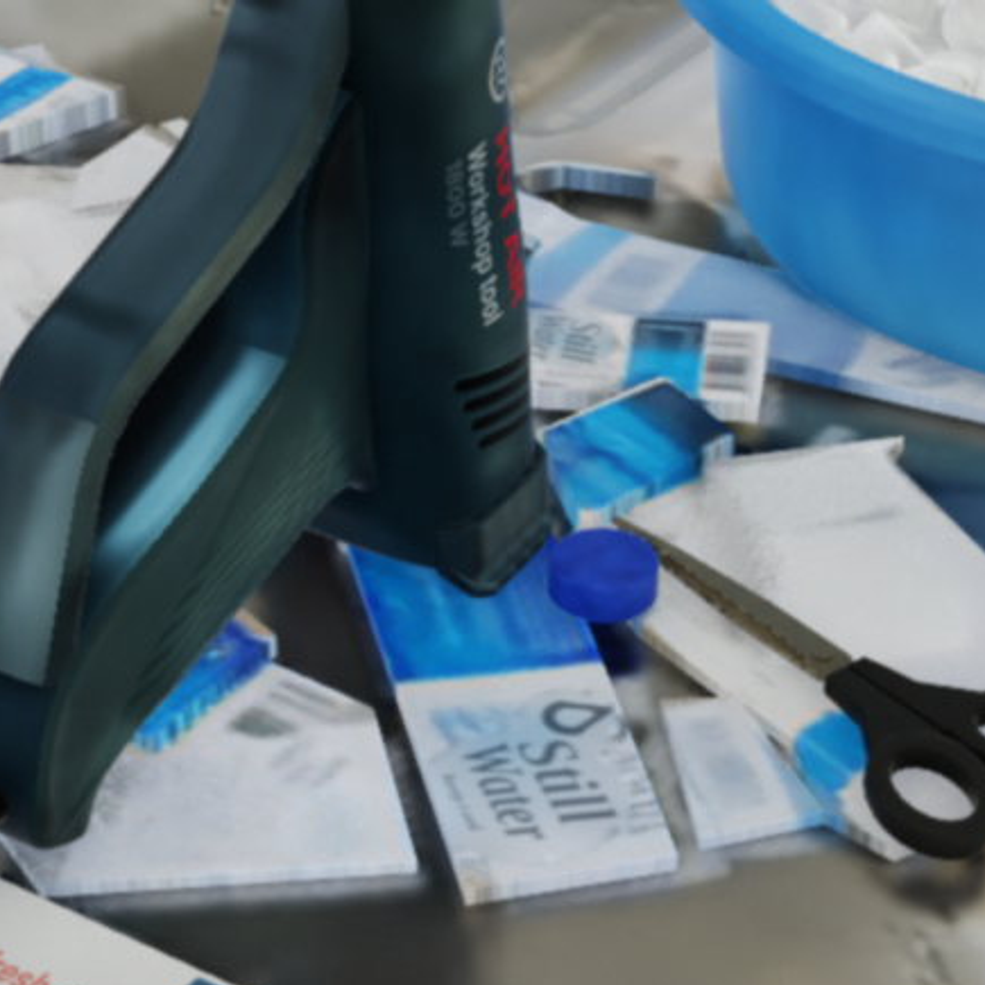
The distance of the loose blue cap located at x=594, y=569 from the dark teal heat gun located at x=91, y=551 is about 15.2 cm.
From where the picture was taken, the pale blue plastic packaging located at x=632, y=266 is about 88.8 cm away.
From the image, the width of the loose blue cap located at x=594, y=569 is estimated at 2.9 cm.
